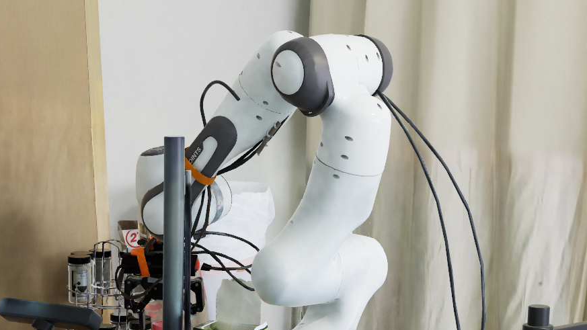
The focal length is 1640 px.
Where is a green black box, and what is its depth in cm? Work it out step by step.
Position in the image: (233, 327)
Edges: (200, 324), (267, 326)
Span in pixels = sqrt((267 - 200)**2 + (326 - 324)**2) = 67 px
True span ~ 13.8 cm
Distance = focal length * true span / span in pixels = 1640 * 13.8 / 67 = 337.8 cm
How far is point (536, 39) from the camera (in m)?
3.64
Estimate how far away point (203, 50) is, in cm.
374.1
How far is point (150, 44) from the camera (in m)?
3.58
